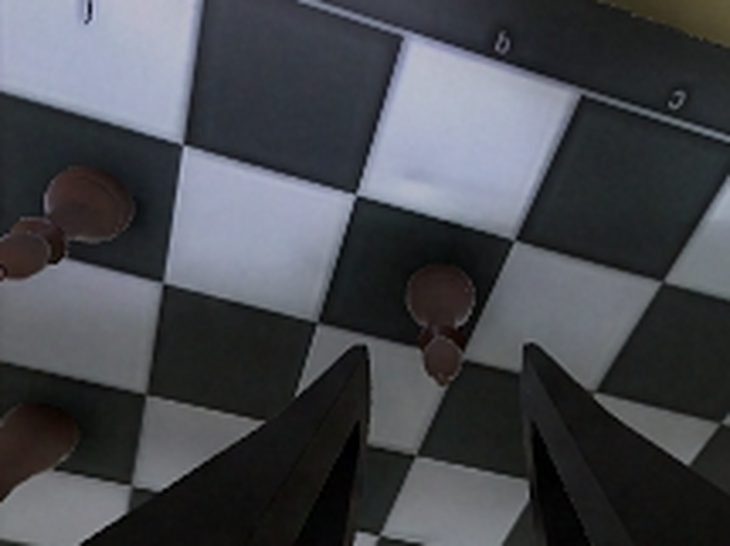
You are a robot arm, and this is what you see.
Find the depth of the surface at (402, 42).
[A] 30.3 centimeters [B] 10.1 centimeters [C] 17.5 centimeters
[B] 10.1 centimeters
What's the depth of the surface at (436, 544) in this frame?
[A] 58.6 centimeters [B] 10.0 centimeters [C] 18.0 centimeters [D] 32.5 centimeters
[C] 18.0 centimeters
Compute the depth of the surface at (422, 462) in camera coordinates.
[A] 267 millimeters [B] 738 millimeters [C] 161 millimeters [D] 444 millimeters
[C] 161 millimeters
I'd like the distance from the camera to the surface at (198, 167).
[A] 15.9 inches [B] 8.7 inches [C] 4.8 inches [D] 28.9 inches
[C] 4.8 inches
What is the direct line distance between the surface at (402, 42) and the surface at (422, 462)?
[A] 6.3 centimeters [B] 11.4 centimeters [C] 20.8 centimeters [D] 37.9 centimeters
[B] 11.4 centimeters
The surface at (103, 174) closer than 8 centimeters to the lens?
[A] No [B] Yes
[A] No
